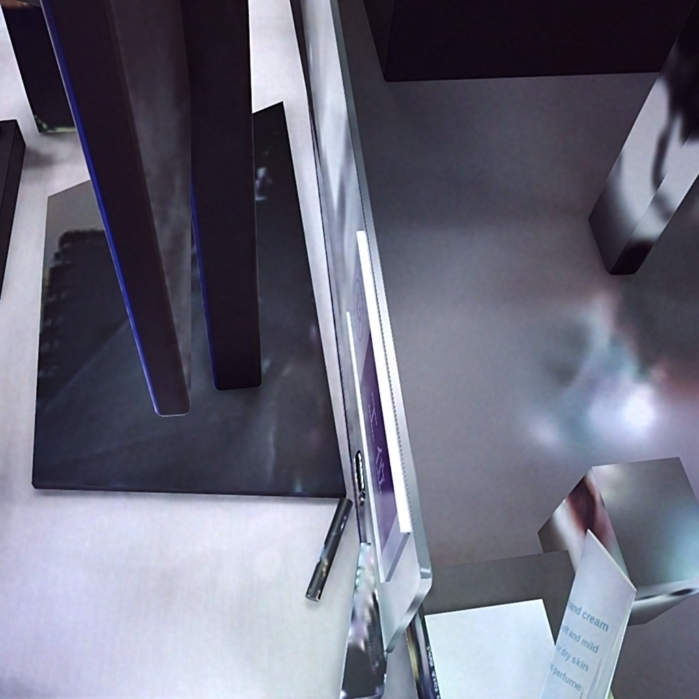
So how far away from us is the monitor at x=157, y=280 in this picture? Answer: From the viewpoint of this photo, the monitor at x=157, y=280 is 20.0 centimeters away.
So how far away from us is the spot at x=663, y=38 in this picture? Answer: From the viewpoint of this photo, the spot at x=663, y=38 is 79.3 centimeters away.
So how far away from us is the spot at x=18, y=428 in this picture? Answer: From the viewpoint of this photo, the spot at x=18, y=428 is 55.5 centimeters away.
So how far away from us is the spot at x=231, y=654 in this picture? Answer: From the viewpoint of this photo, the spot at x=231, y=654 is 48.4 centimeters away.
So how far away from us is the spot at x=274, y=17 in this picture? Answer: From the viewpoint of this photo, the spot at x=274, y=17 is 83.5 centimeters away.
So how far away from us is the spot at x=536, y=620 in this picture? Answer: From the viewpoint of this photo, the spot at x=536, y=620 is 44.2 centimeters away.
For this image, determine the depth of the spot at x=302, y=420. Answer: From the viewpoint of this photo, the spot at x=302, y=420 is 56.5 centimeters away.
